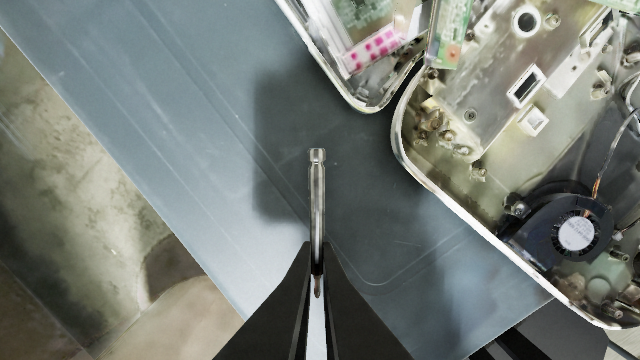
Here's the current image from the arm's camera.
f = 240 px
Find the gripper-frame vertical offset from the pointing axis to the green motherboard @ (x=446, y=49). up by 9 centimetres
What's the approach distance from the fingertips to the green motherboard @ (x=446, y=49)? roughly 3 centimetres
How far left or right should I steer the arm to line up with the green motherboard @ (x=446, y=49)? right by 5 centimetres
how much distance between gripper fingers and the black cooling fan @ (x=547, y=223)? roughly 14 centimetres
